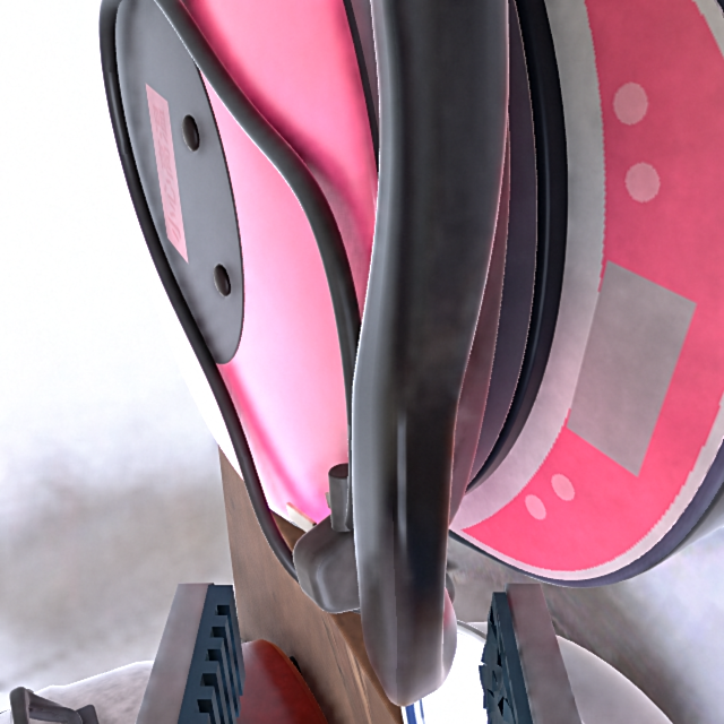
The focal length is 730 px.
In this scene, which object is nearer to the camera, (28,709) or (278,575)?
(28,709)

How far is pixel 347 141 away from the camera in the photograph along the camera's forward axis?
172 mm

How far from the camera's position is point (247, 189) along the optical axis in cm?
22.2

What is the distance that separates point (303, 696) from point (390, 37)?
56.0cm

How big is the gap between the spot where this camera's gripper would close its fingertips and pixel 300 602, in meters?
0.49

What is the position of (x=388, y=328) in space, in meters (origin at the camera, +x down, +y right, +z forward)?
(-0.005, 0.004, 0.110)

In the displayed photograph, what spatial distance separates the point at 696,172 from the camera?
158mm

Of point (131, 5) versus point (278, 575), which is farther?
point (278, 575)

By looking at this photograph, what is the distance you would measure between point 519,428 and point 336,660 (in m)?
0.38

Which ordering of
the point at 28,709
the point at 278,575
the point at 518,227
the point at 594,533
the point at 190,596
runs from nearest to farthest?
the point at 190,596 → the point at 518,227 → the point at 594,533 → the point at 28,709 → the point at 278,575

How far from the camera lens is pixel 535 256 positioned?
190 mm

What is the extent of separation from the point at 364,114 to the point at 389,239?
0.07m

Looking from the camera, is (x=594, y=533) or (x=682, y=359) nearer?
(x=682, y=359)

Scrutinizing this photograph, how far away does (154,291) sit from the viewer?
400 mm

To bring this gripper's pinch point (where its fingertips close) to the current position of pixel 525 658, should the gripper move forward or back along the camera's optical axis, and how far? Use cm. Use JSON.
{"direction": "back", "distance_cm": 1.8}

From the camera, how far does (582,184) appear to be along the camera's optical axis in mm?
184

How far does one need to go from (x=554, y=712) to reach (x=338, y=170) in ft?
0.42

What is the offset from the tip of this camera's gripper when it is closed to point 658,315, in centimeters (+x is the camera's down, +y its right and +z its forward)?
(-5.8, 7.3, 5.4)

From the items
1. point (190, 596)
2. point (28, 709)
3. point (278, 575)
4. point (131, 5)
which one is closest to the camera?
point (190, 596)

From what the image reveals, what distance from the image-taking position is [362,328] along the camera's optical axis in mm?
117

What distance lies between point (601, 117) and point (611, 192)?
0.059ft

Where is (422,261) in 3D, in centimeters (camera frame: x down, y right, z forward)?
(-1.5, 0.9, 11.1)

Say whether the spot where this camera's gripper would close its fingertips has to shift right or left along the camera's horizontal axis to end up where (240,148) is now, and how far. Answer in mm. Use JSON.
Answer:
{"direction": "left", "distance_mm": 36}

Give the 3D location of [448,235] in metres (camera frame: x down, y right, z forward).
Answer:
(-0.020, 0.014, 0.114)

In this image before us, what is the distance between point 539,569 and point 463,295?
0.17 metres

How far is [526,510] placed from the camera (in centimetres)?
24.7

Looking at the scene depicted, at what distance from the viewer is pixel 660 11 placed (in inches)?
6.03
